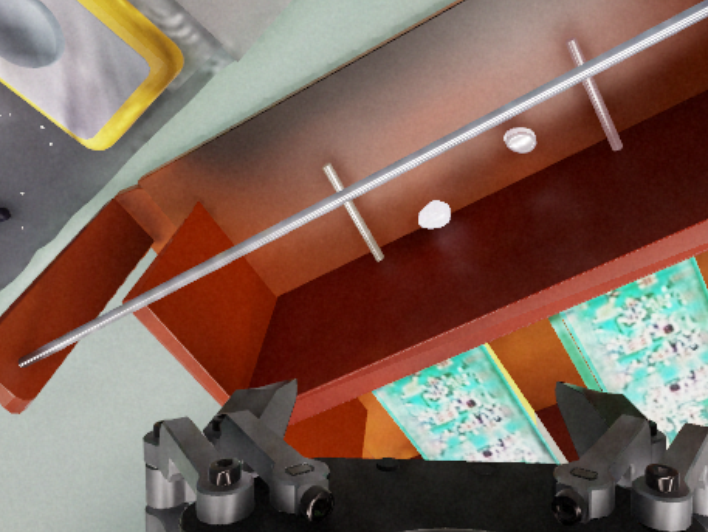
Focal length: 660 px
Okay, pixel (445, 193) versus pixel (471, 478): which one's closer to the camera? Reply in plain English.
The closer one is pixel (471, 478).
Which would the camera see as farther away: pixel (324, 297) or pixel (584, 8)? Reply in plain English.
I think pixel (324, 297).
I need to know if pixel (482, 67) is closer than 68 centimeters to the camera.
yes
Estimate how far from the lens pixel (242, 303) is. Answer in cm. Reply in plain English.
That's 42.7 centimeters.
